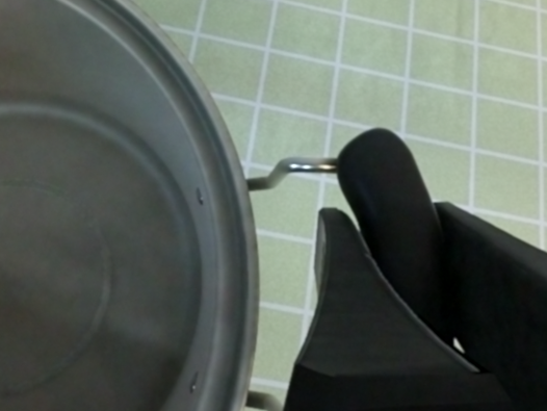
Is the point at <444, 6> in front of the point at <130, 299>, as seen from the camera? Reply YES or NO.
NO
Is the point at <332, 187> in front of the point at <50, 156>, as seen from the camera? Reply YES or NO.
NO
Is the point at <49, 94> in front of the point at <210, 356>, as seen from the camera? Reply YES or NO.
NO
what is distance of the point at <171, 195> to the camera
0.250 meters
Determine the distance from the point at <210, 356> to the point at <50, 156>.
0.170 meters
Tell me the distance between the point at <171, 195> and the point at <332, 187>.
0.099 meters
